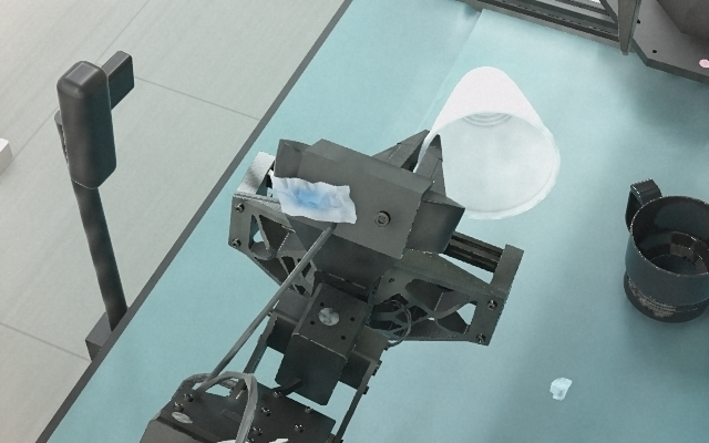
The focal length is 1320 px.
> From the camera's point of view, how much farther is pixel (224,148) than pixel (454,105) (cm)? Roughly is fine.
approx. 131 centimetres
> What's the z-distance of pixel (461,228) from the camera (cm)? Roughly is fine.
approx. 101 centimetres
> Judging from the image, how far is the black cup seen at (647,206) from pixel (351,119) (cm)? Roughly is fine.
approx. 27 centimetres
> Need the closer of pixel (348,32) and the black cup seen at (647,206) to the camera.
the black cup seen at (647,206)
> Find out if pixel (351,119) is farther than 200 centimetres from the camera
no
